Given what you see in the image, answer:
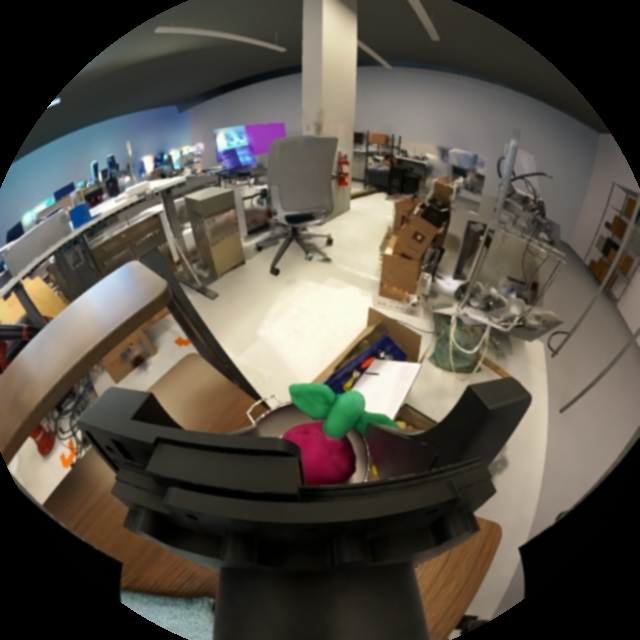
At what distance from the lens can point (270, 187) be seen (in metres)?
1.487

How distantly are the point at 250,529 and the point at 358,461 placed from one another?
17.9 cm

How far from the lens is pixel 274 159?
134.0 centimetres

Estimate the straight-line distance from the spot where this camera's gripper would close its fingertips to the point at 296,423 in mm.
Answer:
65

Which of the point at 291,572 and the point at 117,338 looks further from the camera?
the point at 117,338

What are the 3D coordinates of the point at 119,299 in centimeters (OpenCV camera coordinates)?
(-20.3, -2.1, 18.1)

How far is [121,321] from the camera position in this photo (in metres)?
0.158

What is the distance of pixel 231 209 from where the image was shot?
146.9 cm

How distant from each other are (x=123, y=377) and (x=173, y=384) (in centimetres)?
122.4

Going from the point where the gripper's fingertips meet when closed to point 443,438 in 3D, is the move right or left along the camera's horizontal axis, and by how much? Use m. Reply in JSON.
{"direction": "right", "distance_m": 0.044}

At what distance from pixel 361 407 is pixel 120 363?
1.411 m

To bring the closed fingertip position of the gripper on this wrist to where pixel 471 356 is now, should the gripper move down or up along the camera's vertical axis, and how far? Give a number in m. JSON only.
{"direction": "down", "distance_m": 0.124}

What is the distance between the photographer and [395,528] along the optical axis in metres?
0.030

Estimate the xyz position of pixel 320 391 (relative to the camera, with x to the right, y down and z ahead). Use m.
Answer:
(0.000, 0.051, 0.163)

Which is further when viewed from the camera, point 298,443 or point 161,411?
point 298,443

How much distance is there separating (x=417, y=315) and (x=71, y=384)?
1.499m

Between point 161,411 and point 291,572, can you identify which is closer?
point 291,572

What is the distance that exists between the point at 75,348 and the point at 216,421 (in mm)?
167

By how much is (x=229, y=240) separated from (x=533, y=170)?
1.868 m

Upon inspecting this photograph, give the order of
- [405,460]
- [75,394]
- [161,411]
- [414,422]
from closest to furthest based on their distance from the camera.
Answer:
[161,411], [405,460], [414,422], [75,394]

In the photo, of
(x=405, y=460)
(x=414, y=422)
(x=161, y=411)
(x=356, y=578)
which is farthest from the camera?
(x=414, y=422)

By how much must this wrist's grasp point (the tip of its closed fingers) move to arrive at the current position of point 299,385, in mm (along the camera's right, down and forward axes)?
(-10, -28, 17)

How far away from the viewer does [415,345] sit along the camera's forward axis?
0.997 metres

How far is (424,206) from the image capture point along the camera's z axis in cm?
140.2

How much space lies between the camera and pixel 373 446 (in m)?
0.132

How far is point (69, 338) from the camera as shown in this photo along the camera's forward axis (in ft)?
0.460

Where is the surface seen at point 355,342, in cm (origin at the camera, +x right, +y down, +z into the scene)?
(15.3, 9.7, 101.6)
